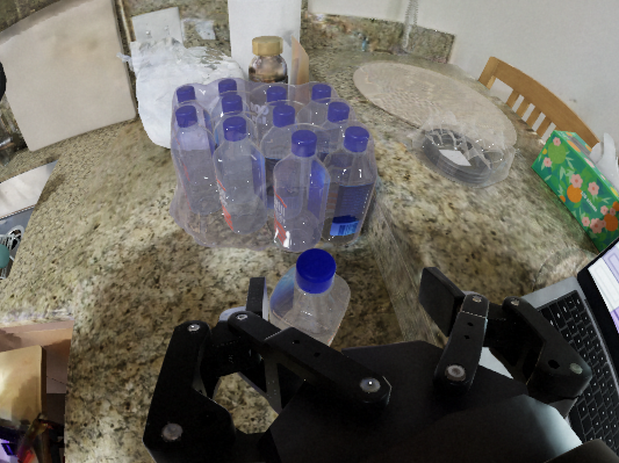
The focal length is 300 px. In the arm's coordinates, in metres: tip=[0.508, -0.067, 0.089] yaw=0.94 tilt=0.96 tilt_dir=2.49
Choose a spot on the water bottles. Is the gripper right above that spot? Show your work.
Water bottles: at (335, 230)
Where the gripper would land: (325, 329)
Gap right in the picture ≈ 0.046 m
Gap up in the picture ≈ 0.174 m
Picture right, in the arm's axes = (cos(yaw), sin(yaw)) = (cos(0.94), sin(0.94)) = (0.590, 0.808)
Picture up, in the arm's axes = (-sin(yaw), cos(yaw)) = (-0.808, 0.590)
Move = gap right * picture right + gap up * picture up = 0.046 * (0.590, 0.808) + 0.174 * (-0.808, 0.590) = (-0.113, 0.140) m
Target = tip + move = (0.508, -0.067) + (-0.113, 0.140) = (0.395, 0.073) m
Length of the move = sqrt((-0.113)^2 + 0.140^2) = 0.180 m
Lined up (within 0.02 m)? 0.180 >= 0.02, so no
